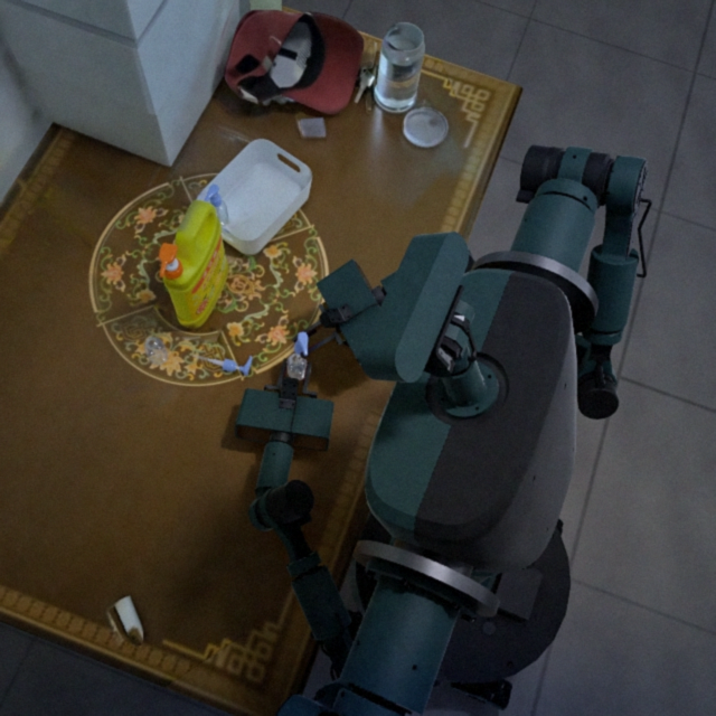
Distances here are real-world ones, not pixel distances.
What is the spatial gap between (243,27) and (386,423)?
985 millimetres

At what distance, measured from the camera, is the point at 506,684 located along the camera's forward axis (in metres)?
1.793

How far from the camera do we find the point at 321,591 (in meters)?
1.110

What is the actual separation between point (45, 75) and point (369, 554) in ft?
3.587

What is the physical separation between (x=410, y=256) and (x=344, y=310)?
20.52 inches

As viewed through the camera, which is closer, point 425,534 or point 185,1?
point 425,534

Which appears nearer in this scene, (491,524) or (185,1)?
(491,524)

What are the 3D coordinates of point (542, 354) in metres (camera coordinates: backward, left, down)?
(-0.828, -0.198, -0.004)

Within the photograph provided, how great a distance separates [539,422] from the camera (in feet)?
2.627

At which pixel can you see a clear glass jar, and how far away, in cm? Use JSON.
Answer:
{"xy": [395, 52], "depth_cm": 146.1}

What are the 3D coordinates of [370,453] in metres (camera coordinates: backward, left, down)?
(-0.835, -0.014, 0.104)

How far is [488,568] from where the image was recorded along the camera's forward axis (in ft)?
2.834

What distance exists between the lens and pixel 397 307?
0.692 metres

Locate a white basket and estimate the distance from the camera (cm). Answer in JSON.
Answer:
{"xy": [278, 188], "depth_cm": 151.6}

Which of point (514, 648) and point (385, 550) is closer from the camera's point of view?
point (385, 550)

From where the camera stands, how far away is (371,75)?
162.1 centimetres

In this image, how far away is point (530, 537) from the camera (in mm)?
903

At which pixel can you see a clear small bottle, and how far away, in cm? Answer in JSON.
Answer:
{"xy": [154, 350], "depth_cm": 131.8}

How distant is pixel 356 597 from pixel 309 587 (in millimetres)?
742

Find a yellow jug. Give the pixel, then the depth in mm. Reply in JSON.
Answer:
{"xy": [191, 305], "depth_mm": 1307}

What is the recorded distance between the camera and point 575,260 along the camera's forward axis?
97.2 cm

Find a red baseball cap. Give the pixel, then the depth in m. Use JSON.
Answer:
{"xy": [298, 43], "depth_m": 1.565}
